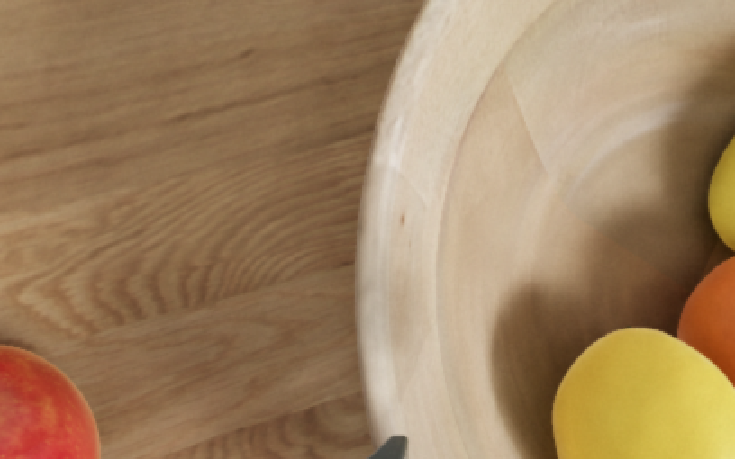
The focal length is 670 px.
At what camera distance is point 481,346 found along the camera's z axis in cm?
22.6

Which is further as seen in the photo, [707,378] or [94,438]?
[94,438]

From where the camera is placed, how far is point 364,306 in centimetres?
16.3

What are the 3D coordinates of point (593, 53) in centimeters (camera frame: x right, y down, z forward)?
(8.6, -6.7, 24.5)

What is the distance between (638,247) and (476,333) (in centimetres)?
9.7

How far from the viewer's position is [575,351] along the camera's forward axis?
261 mm

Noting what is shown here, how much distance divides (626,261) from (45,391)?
0.21 m

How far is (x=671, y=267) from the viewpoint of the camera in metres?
0.28

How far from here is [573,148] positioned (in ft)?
0.86

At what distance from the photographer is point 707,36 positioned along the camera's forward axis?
0.26m

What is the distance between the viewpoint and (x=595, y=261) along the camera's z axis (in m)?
0.27

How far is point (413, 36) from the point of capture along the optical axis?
0.569 ft

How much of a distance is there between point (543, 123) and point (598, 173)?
0.140ft

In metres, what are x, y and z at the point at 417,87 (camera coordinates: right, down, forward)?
(0.014, -0.037, 0.174)

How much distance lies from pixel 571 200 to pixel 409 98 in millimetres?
121

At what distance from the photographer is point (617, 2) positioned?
237mm

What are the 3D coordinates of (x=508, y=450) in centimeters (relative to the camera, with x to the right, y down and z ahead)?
(4.8, 7.4, 21.9)

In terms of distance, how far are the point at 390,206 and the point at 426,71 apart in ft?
0.12

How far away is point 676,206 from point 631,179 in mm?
25
